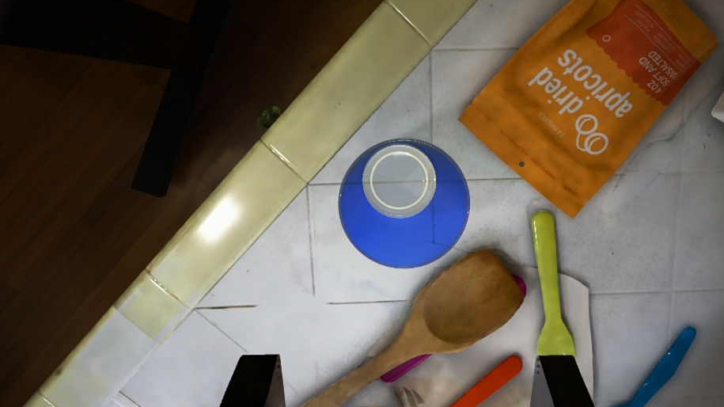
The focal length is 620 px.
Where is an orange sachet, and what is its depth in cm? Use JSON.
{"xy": [615, 52], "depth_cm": 48.3}
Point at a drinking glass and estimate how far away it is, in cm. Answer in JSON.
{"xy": [384, 196], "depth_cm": 53.1}
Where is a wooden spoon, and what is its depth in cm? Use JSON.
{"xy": [472, 279], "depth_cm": 54.4}
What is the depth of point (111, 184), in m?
1.42
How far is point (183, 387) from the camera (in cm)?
57.3
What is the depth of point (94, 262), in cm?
146.3
